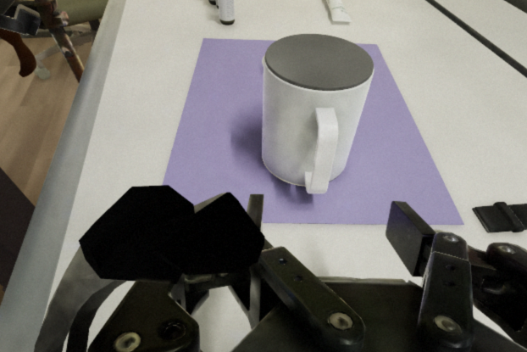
The white mug near x=324, y=125 has a width of 8 cm.
From where the picture was taken, the bottle near x=226, y=3 is about 48 cm away.
The object referred to as the white mug near x=324, y=125 is roughly 13 cm long.
Of the pair the white tube near x=337, y=4 and the white mug near x=324, y=125, the one farther out is the white tube.
